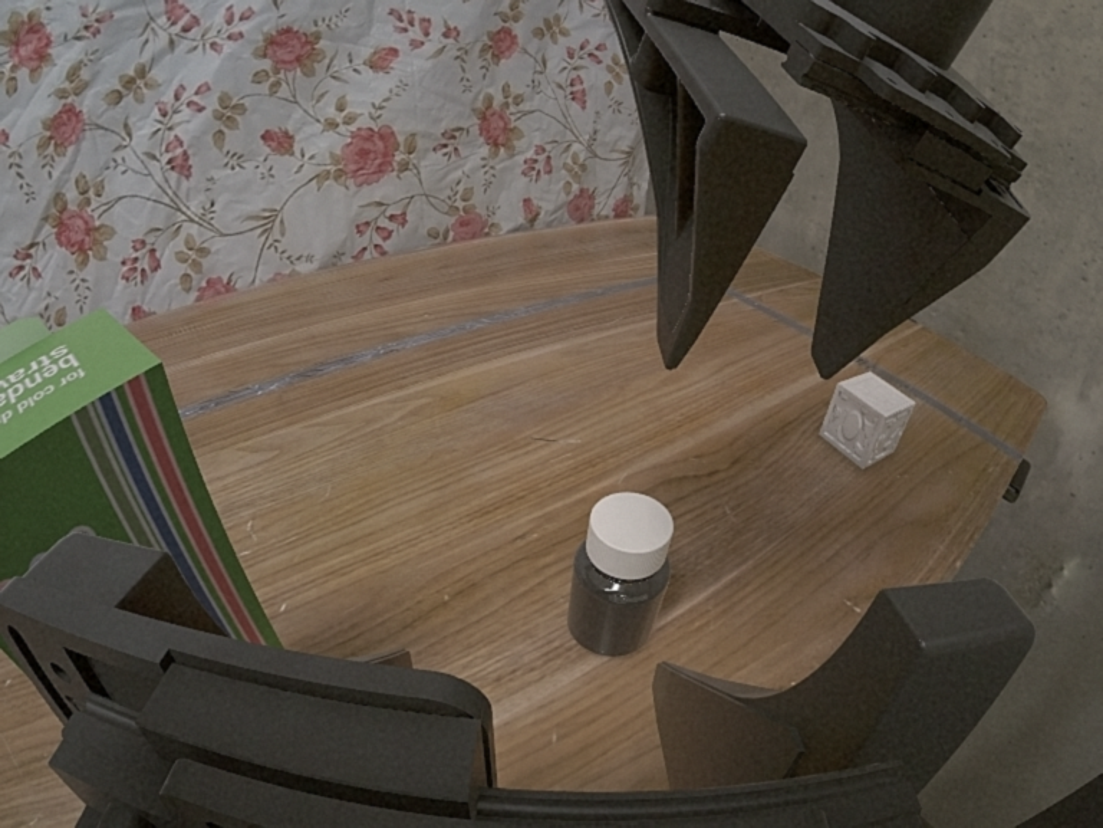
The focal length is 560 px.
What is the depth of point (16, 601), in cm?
3.9
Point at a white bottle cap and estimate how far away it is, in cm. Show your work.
Pixel: (616, 522)
Opposite edges: (589, 526), (669, 546)
Size in pixels = sqrt((669 - 589)^2 + (546 - 526)^2) = 82 px
True size ≈ 3.6 cm
Depth = focal length * true size / size in pixels = 560 * 3.6 / 82 = 24.6 cm
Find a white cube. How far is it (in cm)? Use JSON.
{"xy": [869, 406], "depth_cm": 38.5}
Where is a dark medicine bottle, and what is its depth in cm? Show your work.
Pixel: (619, 615)
Opposite edges: (570, 591), (658, 610)
Size in pixels = sqrt((658 - 570)^2 + (610 - 591)^2) = 90 px
True size ≈ 4.3 cm
Depth = focal length * true size / size in pixels = 560 * 4.3 / 90 = 26.8 cm
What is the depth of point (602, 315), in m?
0.603
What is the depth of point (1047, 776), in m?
0.555
